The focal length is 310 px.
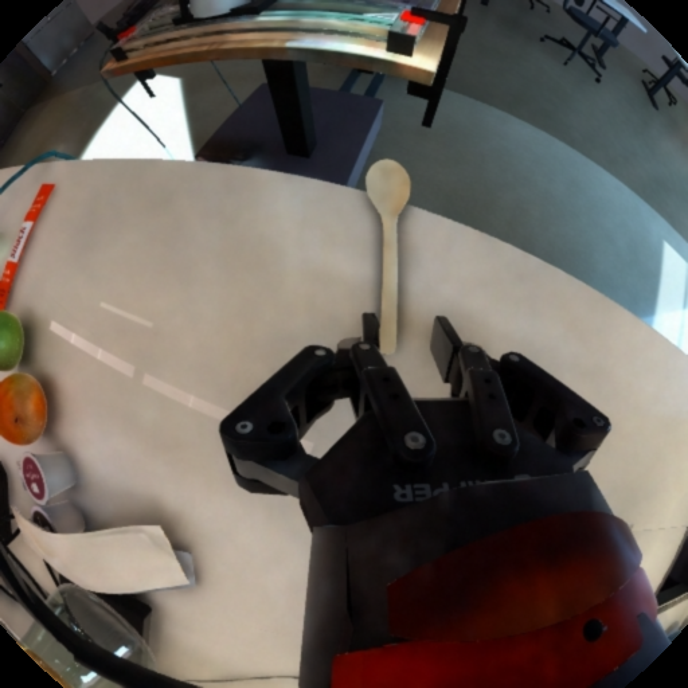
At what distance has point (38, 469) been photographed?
0.151 m

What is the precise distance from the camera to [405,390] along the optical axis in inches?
3.68

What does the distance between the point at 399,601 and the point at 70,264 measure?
357mm

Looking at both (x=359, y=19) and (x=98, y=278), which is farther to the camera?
(x=359, y=19)

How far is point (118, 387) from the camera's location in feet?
0.664

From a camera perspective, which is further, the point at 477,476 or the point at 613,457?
the point at 613,457

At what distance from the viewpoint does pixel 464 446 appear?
3.16 inches

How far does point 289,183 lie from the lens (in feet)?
0.706

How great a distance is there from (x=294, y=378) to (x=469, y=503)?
0.077 meters

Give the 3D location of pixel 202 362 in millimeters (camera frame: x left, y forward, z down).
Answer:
(102, 203, 13)

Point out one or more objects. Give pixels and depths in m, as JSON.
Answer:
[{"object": "small coffee pod cup", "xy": [42, 481], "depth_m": 0.150}, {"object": "cream spoon", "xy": [390, 179], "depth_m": 0.212}, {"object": "white folded paper", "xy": [113, 548], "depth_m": 0.150}, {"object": "red-orange fruit", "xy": [20, 399], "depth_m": 0.159}, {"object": "red long packet", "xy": [12, 261], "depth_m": 0.206}]

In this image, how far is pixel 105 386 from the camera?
20.3cm

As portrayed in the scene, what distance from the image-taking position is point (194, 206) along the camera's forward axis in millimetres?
215

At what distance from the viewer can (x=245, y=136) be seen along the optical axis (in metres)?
0.855

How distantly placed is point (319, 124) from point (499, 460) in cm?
111.3

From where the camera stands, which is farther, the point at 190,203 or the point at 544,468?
the point at 190,203

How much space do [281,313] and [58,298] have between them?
0.809 ft

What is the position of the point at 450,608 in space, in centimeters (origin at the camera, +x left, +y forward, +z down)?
(-1.3, 2.6, 3.2)
